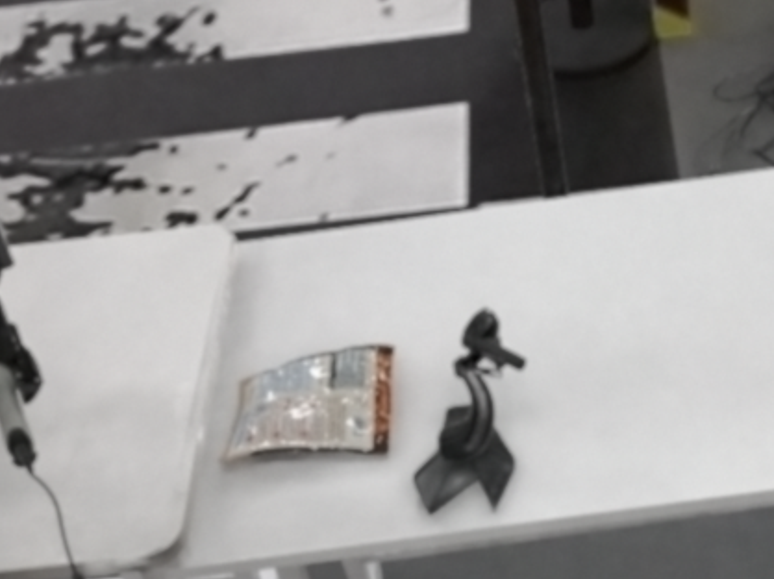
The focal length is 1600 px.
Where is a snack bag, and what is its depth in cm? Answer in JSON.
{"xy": [321, 420], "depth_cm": 188.7}
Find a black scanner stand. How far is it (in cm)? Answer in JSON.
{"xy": [447, 470], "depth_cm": 181.7}
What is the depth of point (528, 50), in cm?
295.5
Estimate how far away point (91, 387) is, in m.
1.964
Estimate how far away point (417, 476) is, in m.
1.829
